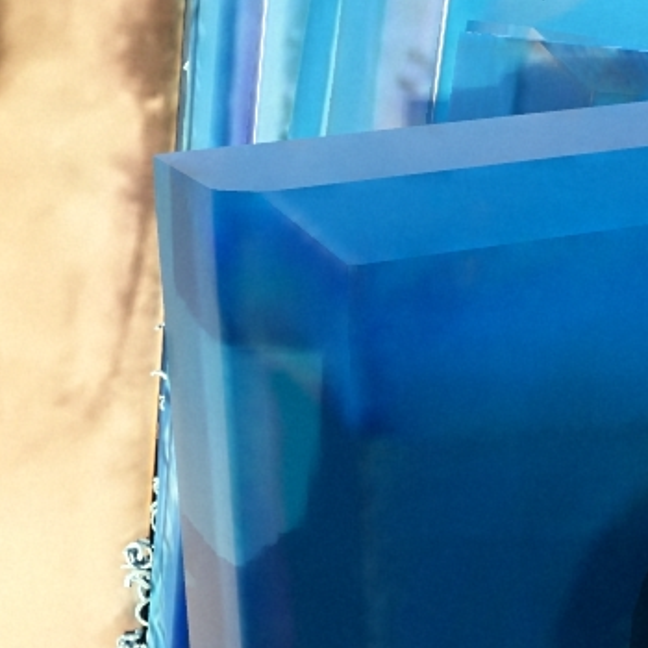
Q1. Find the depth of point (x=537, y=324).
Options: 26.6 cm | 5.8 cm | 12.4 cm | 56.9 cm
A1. 12.4 cm

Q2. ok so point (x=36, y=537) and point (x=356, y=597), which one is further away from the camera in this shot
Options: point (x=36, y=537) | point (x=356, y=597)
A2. point (x=36, y=537)

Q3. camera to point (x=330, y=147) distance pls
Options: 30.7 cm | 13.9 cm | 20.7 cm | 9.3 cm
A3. 13.9 cm

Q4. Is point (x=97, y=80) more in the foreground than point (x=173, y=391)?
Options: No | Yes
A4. No

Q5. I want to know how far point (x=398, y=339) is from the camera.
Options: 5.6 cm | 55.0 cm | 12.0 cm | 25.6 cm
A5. 12.0 cm

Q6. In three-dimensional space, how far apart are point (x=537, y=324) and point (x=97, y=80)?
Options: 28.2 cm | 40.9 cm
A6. 28.2 cm

